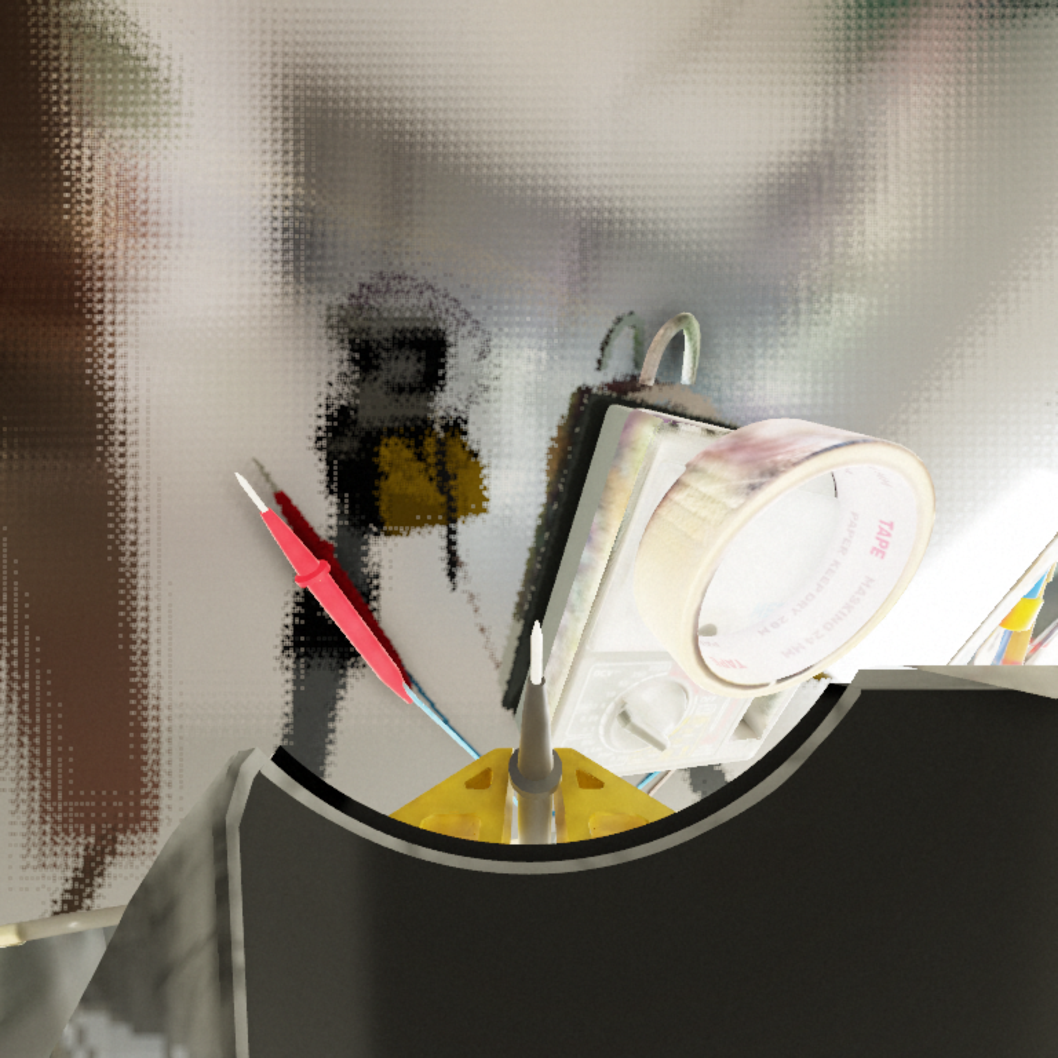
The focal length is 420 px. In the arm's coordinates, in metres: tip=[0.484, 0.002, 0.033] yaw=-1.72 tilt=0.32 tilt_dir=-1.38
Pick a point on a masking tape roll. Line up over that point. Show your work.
Masking tape roll: at (740, 464)
Going straight down, the gripper lands at: (475, 601)
Offset right in the picture ≈ 0.064 m
Offset up in the picture ≈ 0.064 m
Picture right, in the arm's axes = (cos(yaw), sin(yaw)) = (cos(-1.72), sin(-1.72)) = (-0.149, -0.989)
Picture up, in the arm's axes = (-sin(yaw), cos(yaw)) = (0.989, -0.149)
Move = offset right × picture right + offset up × picture up = 0.064 × (-0.149, -0.989) + 0.064 × (0.989, -0.149) = (0.054, -0.073) m
New position = tip + move = (0.484, 0.002) + (0.054, -0.073) = (0.538, -0.071) m
Length of the move = √(0.054² + (-0.073)²) = 0.091 m
Already lined up (within 0.02 m)? 0.091 ≥ 0.02, so no
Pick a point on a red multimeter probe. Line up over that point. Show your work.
Red multimeter probe: at (301, 561)
Going straight down, the gripper lands at: (475, 601)
Offset right in the picture ≈ -0.055 m
Offset up in the picture ≈ 0.031 m
Picture right, in the arm's axes = (cos(yaw), sin(yaw)) = (cos(-1.72), sin(-1.72)) = (-0.149, -0.989)
Picture up, in the arm's axes = (-sin(yaw), cos(yaw)) = (0.989, -0.149)
Move = offset right × picture right + offset up × picture up = -0.055 × (-0.149, -0.989) + 0.031 × (0.989, -0.149) = (0.039, 0.050) m
New position = tip + move = (0.484, 0.002) + (0.039, 0.050) = (0.523, 0.052) m
Length of the move = √(0.039² + 0.050²) = 0.063 m
Already lined up (within 0.02 m)? 0.063 ≥ 0.02, so no
